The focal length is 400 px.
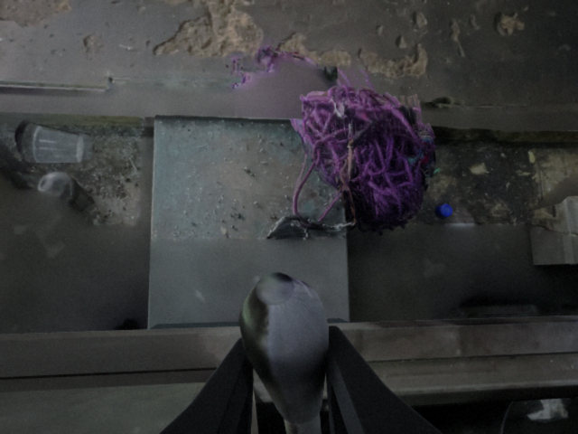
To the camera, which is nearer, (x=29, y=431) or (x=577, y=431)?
(x=29, y=431)

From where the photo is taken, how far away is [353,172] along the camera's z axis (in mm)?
709

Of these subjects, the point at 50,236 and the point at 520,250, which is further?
the point at 520,250

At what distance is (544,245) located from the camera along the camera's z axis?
86.9 centimetres

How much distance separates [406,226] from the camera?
876mm

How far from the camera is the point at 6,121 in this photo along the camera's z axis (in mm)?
774

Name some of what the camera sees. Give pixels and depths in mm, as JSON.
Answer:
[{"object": "clear plastic cup", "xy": [57, 150], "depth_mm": 750}]

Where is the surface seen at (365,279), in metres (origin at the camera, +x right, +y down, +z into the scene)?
(0.160, 0.132, 0.847)

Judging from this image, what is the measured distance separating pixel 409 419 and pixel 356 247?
2.628 feet

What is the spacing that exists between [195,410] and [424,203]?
0.88 meters

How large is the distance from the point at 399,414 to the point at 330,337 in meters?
0.03

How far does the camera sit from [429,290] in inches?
33.90

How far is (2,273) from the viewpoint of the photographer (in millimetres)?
759

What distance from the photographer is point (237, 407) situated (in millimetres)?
83

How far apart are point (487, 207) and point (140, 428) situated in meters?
0.86

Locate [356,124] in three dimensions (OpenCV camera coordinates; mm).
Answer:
(116, -159, 694)

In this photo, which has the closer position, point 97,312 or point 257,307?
point 257,307

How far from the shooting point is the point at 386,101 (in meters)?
0.69
